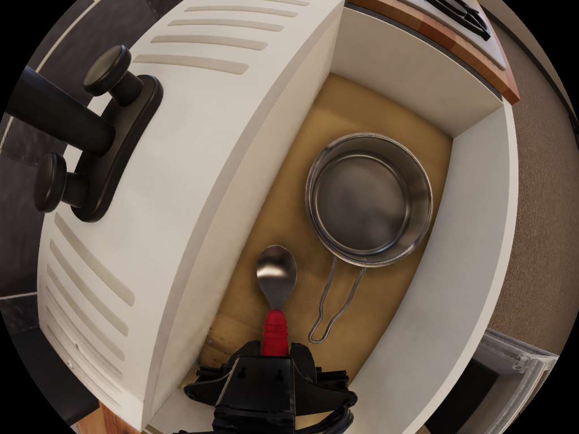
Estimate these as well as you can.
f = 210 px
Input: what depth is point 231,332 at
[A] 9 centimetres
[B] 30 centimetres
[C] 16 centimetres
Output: C
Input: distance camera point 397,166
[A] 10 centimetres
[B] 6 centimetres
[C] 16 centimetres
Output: C
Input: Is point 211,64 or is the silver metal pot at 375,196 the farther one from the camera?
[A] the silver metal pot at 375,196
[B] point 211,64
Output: A
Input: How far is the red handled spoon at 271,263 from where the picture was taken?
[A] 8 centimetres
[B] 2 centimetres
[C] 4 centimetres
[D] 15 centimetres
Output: D
